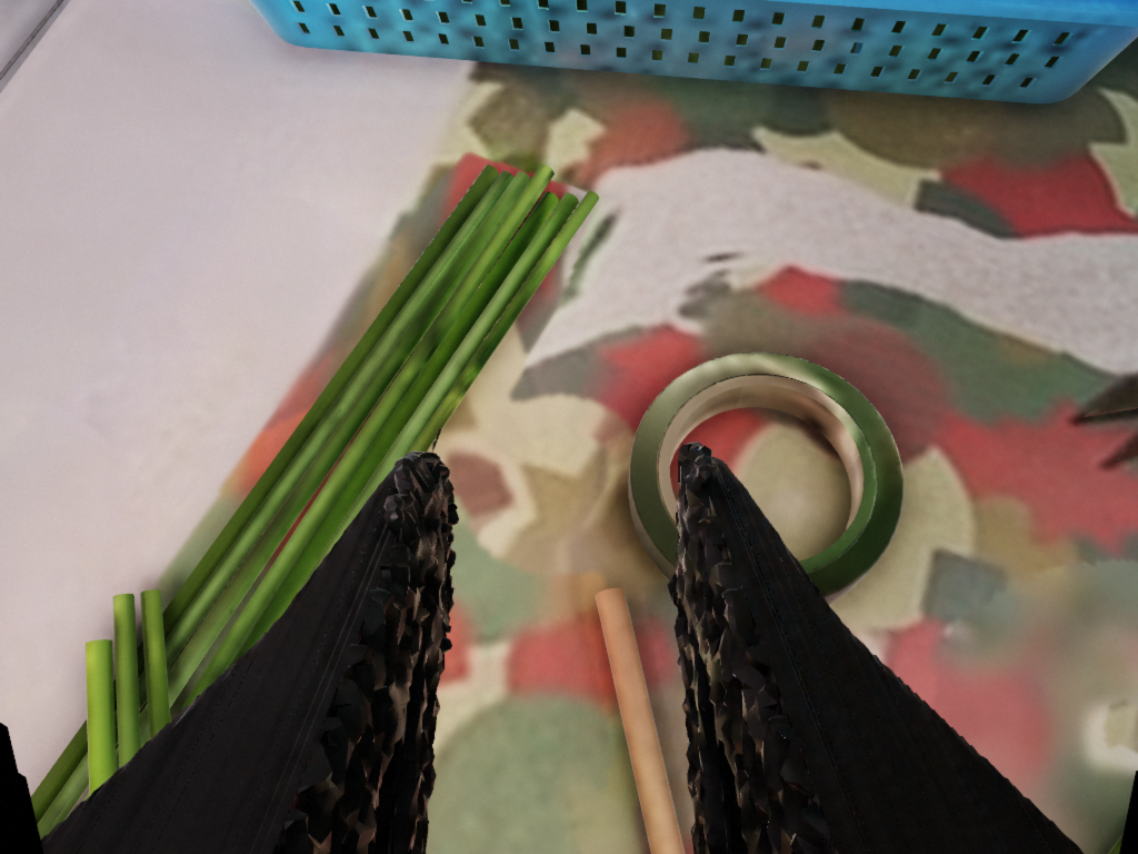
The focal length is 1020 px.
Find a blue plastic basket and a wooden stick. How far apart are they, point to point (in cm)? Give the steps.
Blue plastic basket: pixel (1106, 21), depth ≈ 22.6 cm
Wooden stick: pixel (645, 775), depth ≈ 21.5 cm
Difference in the image plane ≈ 19.3 cm
Depth difference = 22.6 − 21.5 = 1.1 cm
Straight-line distance = √(difference in the image plane² + depth difference²) = √(19.3² + 1.1²) = 19.3 cm
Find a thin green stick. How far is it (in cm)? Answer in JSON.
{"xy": [152, 619], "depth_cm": 22.6}
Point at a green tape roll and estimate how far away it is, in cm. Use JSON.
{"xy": [657, 499], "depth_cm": 23.3}
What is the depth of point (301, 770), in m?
0.064
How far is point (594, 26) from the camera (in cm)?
28.6
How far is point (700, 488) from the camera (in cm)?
10.1
